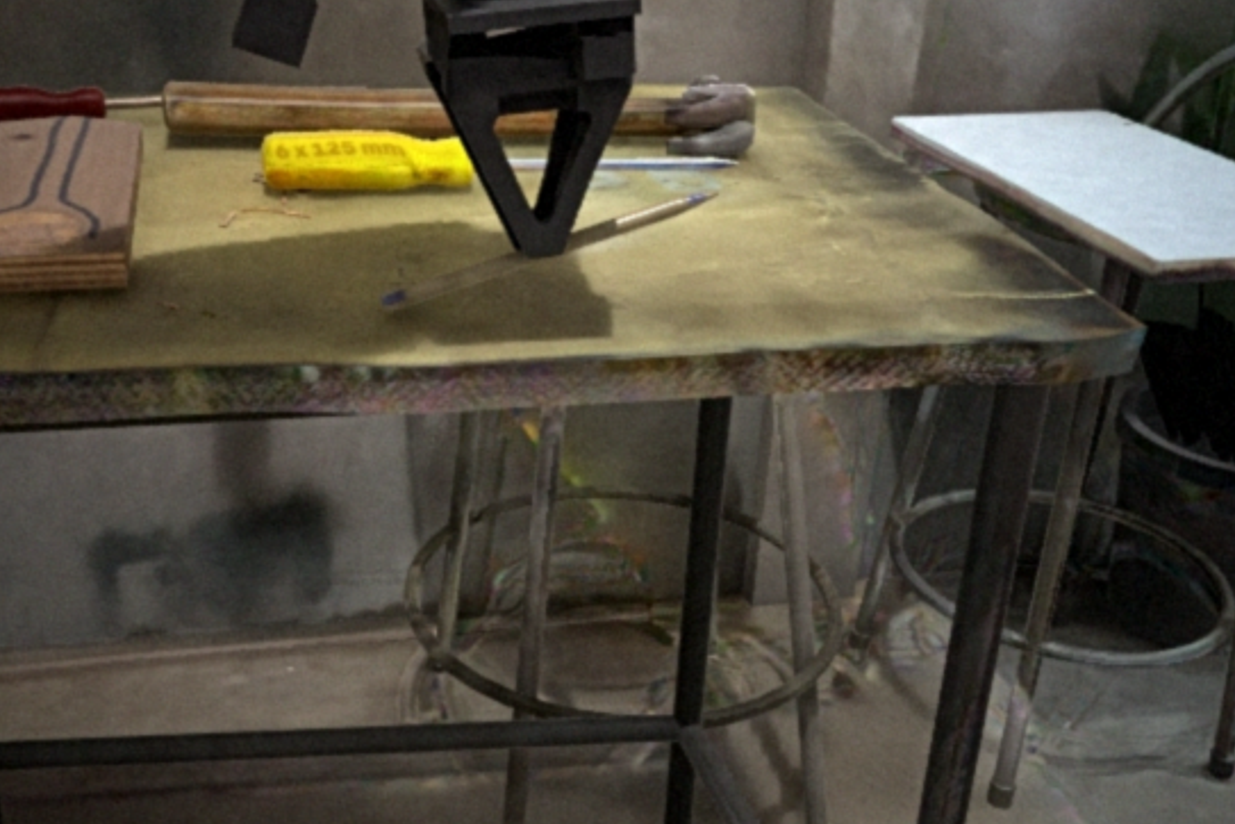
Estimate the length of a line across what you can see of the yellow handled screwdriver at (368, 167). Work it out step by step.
True span ≈ 2.7 cm
Endpoints: (368, 132), (368, 188)
Apparent span = 188 − 132 = 56 px
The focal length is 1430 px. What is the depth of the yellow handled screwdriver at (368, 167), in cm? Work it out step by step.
Distance = focal length × true span / apparent span = 1430 × 2.7 / 56 = 68.9 cm
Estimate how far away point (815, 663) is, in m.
1.24
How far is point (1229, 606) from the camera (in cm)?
138.8
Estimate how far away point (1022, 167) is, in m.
1.25
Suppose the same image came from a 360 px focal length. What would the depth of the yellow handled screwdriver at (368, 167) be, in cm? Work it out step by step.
Distance = focal length × true span / apparent span = 360 × 2.7 / 56 = 17.4 cm
